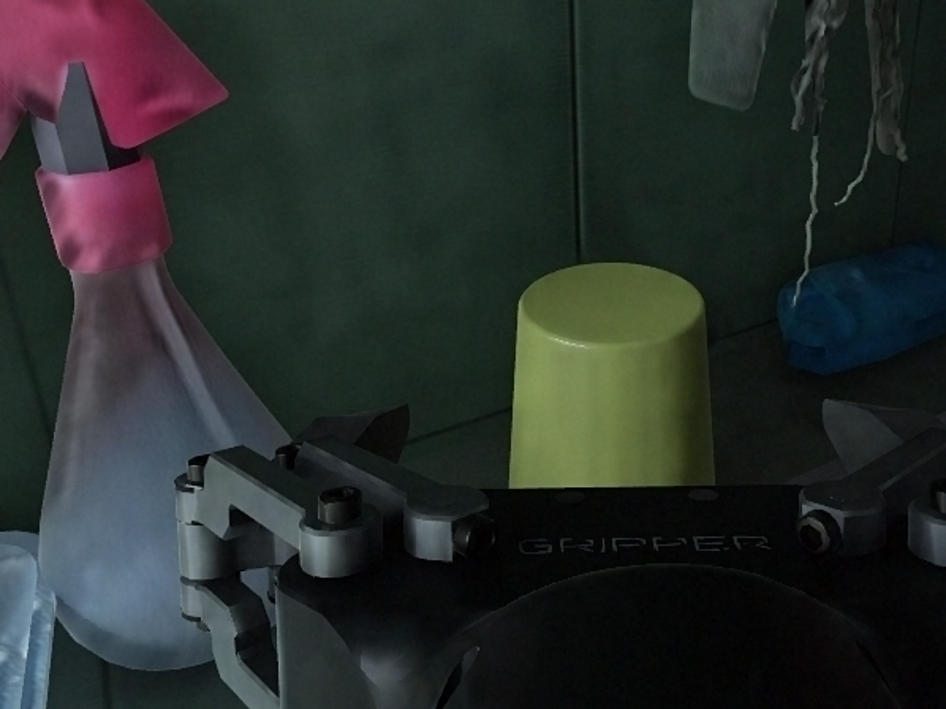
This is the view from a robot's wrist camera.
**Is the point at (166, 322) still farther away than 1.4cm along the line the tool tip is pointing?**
yes

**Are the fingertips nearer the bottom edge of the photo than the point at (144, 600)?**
no

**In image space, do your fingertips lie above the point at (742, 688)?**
yes

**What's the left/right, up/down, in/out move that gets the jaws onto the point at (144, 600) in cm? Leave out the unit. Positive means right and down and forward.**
(-13.3, 6.4, 1.7)

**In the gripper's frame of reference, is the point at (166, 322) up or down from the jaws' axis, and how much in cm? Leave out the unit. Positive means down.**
-1.4

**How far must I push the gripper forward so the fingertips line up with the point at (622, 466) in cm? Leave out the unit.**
6.0

